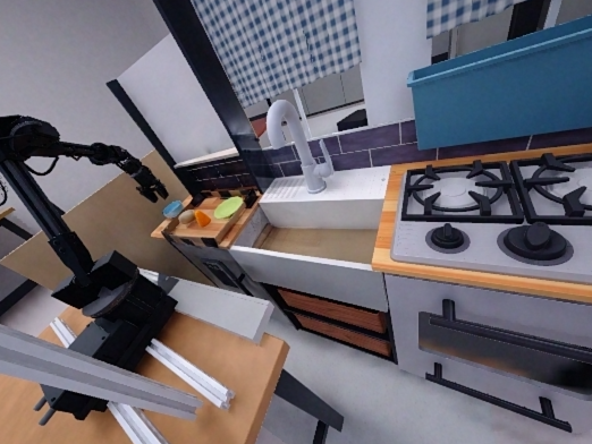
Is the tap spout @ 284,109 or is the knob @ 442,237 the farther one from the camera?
The tap spout is deeper.
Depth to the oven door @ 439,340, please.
Estimated at 46 centimetres.
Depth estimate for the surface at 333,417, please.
That's 56 centimetres.
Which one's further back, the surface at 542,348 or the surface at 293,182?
The surface at 293,182.
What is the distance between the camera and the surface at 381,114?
Somewhere near 45 centimetres.
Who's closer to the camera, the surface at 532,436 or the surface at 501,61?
The surface at 501,61 is nearer.
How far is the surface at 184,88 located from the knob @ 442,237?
Looks like 61 centimetres.
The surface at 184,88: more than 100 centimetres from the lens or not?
Nope.
